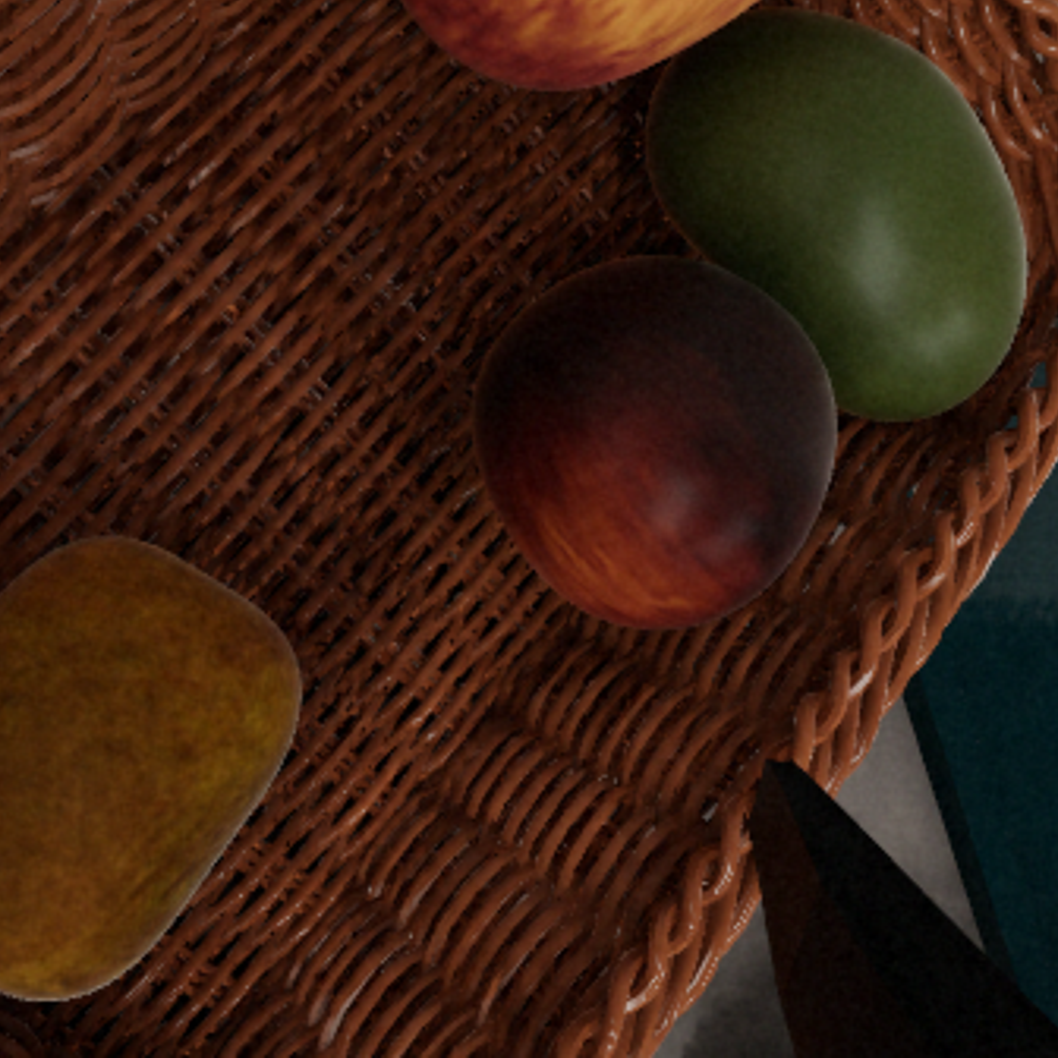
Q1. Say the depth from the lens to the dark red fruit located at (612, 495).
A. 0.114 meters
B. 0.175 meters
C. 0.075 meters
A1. B.

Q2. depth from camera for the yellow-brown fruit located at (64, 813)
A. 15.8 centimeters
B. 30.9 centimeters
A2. A.

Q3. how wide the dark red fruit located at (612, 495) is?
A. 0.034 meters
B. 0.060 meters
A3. B.

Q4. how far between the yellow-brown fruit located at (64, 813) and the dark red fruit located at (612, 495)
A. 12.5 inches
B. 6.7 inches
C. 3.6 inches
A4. C.

